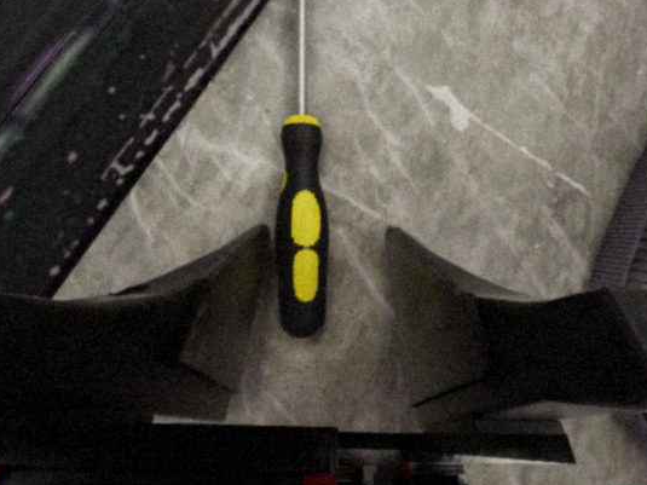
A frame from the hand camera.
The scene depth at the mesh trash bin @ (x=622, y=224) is 164 millimeters.
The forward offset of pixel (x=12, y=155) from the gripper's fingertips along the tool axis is 34 millimeters.
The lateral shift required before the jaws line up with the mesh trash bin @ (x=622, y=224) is 161 millimeters to the right.
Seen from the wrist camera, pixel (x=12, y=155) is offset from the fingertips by 166 millimeters to the left.
